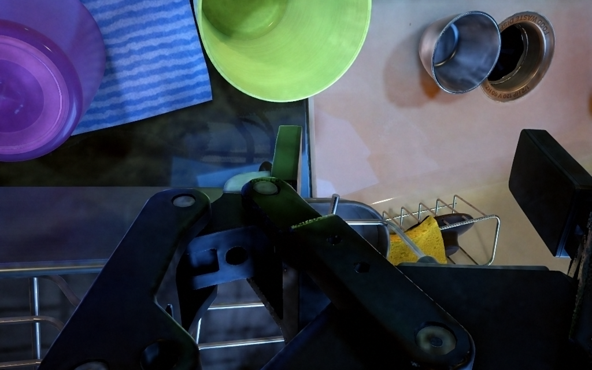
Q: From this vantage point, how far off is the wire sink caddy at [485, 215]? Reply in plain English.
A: I'd estimate 21.0 inches.
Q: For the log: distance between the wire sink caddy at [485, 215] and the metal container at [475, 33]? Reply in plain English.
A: approx 8.4 inches
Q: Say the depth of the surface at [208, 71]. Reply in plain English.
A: 11.7 inches, roughly.
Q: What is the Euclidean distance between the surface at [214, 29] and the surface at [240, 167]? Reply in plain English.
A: The distance is about 3.6 inches.
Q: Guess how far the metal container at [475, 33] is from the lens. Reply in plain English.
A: 23.0 inches, roughly.
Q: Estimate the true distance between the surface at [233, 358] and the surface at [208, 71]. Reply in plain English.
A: Around 8.7 inches, point to point.
